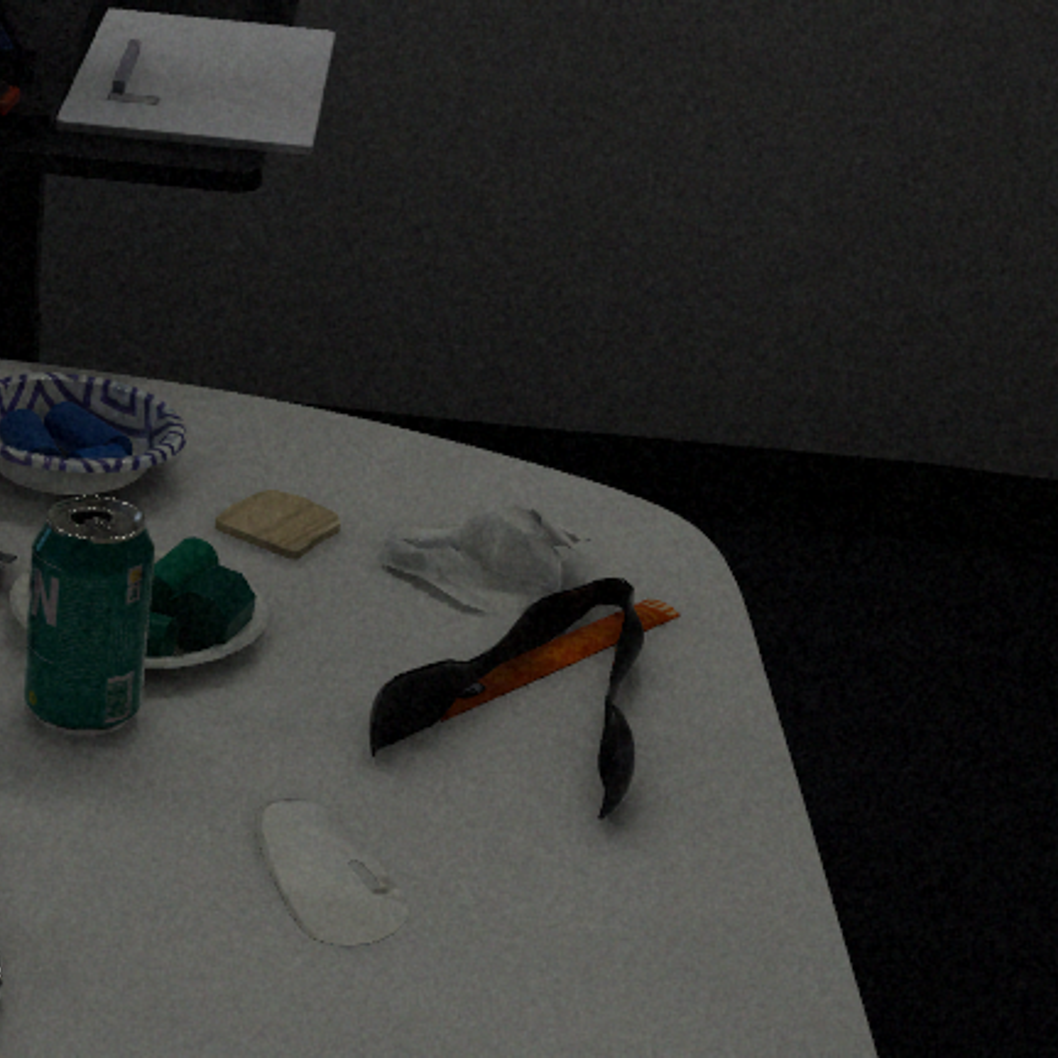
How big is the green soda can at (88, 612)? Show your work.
Actual size ≈ 13.0 cm
Edge pixels: (80, 734), (96, 497)
Size in pixels = √((96 − 80)² + (734 − 497)²) = 238 px
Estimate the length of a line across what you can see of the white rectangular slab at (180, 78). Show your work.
Actual size ≈ 18.5 cm
Edge pixels: (78, 68), (323, 93)
Size in pixels = √((323 − 78)² + (93 − 68)²) = 246 px
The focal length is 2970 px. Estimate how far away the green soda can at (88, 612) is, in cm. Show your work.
Distance = focal length × actual size ÷ size in pixels = 2970 × 13.0 ÷ 238 = 162.2 cm
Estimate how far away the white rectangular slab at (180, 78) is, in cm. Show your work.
Distance = focal length × actual size ÷ size in pixels = 2970 × 18.5 ÷ 246 = 223.4 cm
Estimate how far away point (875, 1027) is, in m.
2.800
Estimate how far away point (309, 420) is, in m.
2.066
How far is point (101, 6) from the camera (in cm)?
241.6
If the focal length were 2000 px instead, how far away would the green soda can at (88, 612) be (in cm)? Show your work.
Distance = focal length × actual size ÷ size in pixels = 2000 × 13.0 ÷ 238 = 109.2 cm
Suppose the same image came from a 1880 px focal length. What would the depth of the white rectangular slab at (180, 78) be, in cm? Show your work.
Distance = focal length × actual size ÷ size in pixels = 1880 × 18.5 ÷ 246 = 141.4 cm
